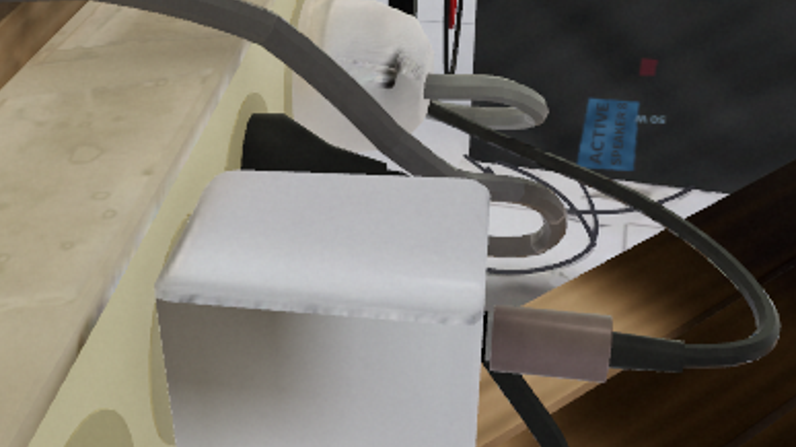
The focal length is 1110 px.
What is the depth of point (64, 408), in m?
0.12
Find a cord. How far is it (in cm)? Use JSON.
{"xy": [729, 353], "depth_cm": 15.5}
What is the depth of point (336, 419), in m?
0.15
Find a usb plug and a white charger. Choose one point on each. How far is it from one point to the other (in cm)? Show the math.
Usb plug: at (539, 332), depth ≈ 15.5 cm
White charger: at (291, 314), depth ≈ 14.4 cm
Offset across the image ≈ 3.5 cm
Depth offset = 15.5 − 14.4 = 1.1 cm
Distance = √(offset across the image² + depth offset²) = √(3.5² + 1.1²) = 3.7 cm
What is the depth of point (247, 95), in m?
0.20
